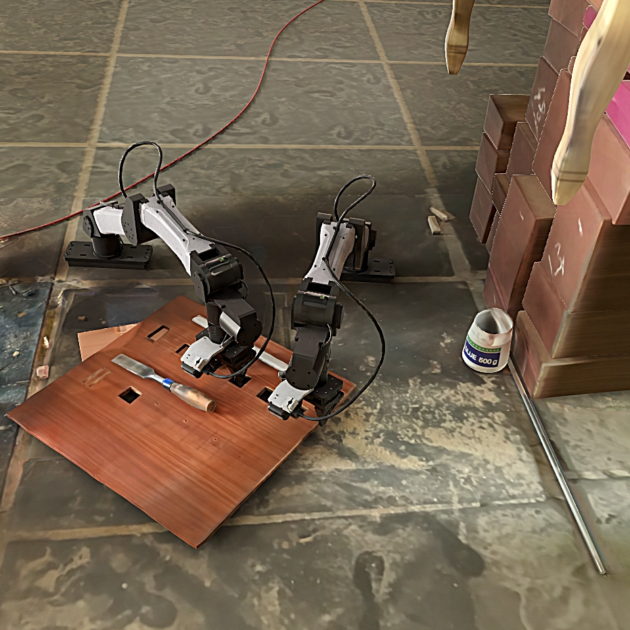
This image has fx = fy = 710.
The depth of the thin metal rod seen at (598, 561) is 124 centimetres.
The white glue pot seen at (486, 337) is roughly 10 centimetres across.
Seen from the camera, the white glue pot seen at (486, 337) lies at a depth of 149 centimetres.
The maximum extent of the white glue pot seen at (486, 337) is roughly 14 centimetres.
